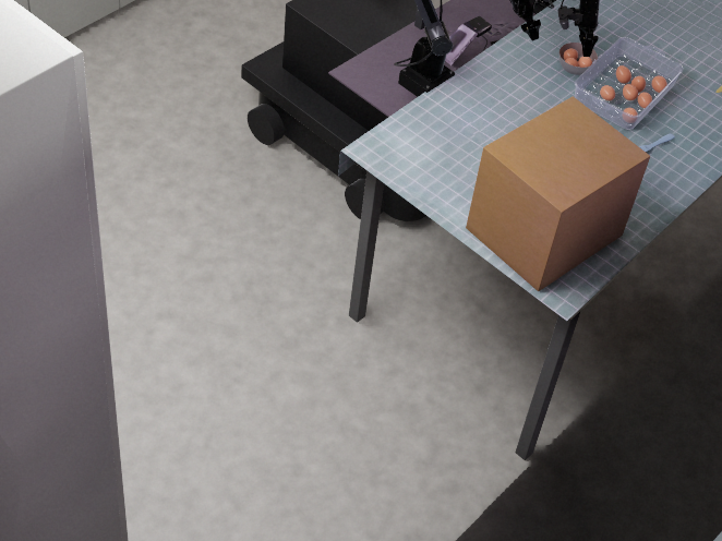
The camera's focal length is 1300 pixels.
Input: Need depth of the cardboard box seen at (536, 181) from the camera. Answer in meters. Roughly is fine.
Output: 3.1 m.
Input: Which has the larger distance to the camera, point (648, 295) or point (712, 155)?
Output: Point (648, 295).
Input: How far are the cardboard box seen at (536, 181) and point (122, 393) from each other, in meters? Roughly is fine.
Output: 1.5 m.
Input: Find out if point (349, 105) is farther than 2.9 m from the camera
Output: Yes.
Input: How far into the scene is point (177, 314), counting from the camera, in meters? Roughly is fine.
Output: 4.1 m.
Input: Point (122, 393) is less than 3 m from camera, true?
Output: No.
